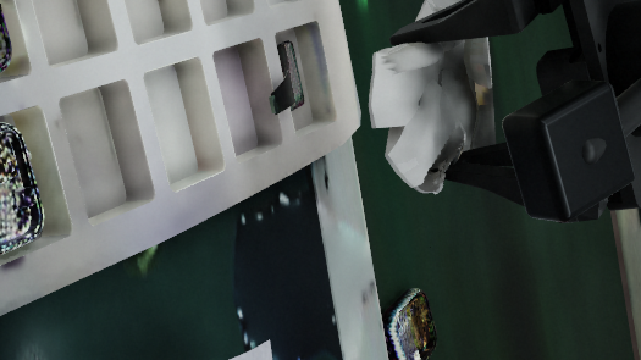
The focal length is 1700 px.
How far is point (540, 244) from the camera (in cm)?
114.1
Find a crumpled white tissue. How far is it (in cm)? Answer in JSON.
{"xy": [449, 101], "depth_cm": 75.6}
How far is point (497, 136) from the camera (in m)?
1.102
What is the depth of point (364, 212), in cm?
92.4
